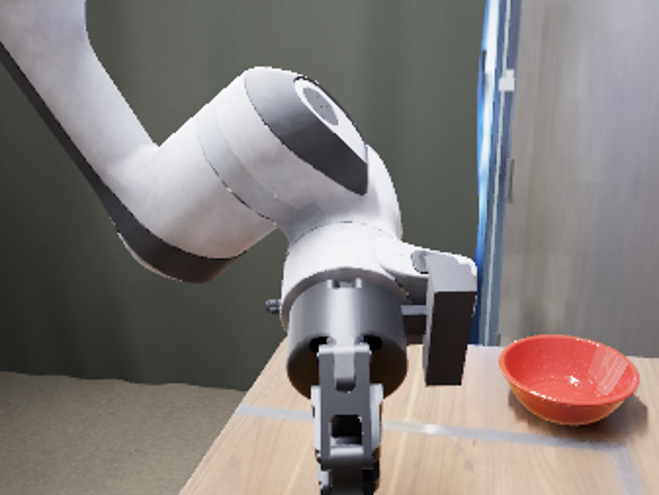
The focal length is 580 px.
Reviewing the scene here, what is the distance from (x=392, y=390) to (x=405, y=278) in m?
0.07

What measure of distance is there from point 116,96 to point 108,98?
10 mm

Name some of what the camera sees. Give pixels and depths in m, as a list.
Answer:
- red bowl [601,378]: 0.723 m

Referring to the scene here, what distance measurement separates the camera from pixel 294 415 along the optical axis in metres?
0.72

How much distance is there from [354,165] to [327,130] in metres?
0.03

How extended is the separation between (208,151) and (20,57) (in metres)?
0.13

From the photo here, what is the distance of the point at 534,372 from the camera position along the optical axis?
2.484ft

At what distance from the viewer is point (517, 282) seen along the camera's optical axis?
78.63 inches

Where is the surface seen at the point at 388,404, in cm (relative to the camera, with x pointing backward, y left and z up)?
(-73.5, -7.8, -20.4)

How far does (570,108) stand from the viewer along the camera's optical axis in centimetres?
179.5

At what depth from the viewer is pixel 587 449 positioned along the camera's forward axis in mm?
625

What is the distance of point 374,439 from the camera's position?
11.38 inches

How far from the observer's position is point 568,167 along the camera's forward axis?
1.85 meters

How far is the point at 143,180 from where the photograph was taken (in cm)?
41.4

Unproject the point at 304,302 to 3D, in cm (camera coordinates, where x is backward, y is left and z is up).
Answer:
(-36.1, 1.4, -3.5)

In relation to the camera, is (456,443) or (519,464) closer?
(519,464)
